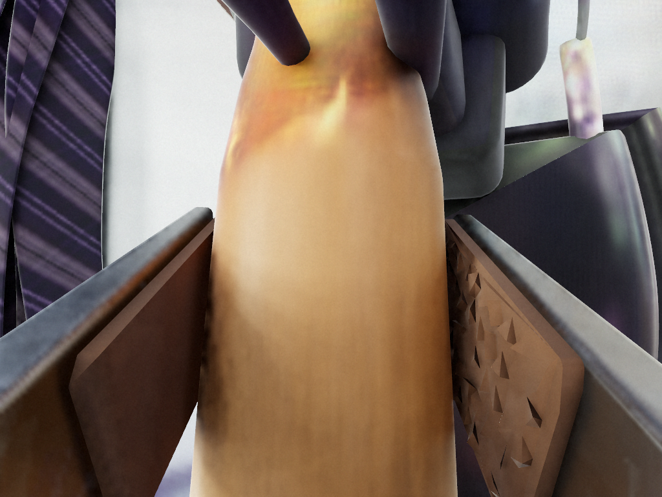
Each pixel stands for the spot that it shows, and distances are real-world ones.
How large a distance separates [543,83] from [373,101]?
0.617 feet

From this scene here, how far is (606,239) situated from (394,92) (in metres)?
0.097

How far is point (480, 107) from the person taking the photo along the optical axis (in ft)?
0.323

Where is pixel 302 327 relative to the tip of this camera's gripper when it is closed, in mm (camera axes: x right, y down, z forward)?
(-4, 5, -31)

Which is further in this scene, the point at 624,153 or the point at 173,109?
the point at 173,109

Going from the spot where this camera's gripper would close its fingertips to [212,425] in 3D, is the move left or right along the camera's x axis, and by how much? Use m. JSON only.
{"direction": "left", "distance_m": 0.017}

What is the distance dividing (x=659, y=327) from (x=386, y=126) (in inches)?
5.26

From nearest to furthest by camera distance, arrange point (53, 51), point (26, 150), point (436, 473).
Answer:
point (436, 473)
point (26, 150)
point (53, 51)

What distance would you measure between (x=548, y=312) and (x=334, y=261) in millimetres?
26

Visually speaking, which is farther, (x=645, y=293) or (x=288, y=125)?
(x=645, y=293)

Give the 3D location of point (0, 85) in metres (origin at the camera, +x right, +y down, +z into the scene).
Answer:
(-0.231, -0.114, 0.296)

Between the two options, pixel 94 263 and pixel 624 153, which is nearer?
pixel 624 153

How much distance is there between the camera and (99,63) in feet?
1.106

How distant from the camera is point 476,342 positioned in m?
0.060

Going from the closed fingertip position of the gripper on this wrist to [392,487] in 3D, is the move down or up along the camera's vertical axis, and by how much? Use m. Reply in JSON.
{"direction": "down", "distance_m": 0.025}

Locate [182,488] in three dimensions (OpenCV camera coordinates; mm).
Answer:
(-99, 160, 281)

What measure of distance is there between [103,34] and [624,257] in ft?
1.274

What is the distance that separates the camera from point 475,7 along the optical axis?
0.302ft

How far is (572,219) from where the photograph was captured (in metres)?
0.128

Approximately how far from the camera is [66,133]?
1.030 feet

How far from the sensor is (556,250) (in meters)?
0.127

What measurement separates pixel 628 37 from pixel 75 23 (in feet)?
1.212

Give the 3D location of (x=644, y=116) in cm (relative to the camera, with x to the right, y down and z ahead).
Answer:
(10.7, -4.5, 14.5)

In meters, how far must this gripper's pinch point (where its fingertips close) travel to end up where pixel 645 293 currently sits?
0.098

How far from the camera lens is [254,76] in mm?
68

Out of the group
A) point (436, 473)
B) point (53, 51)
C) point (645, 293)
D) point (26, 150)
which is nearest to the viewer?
point (436, 473)

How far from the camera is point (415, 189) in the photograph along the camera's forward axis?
62mm
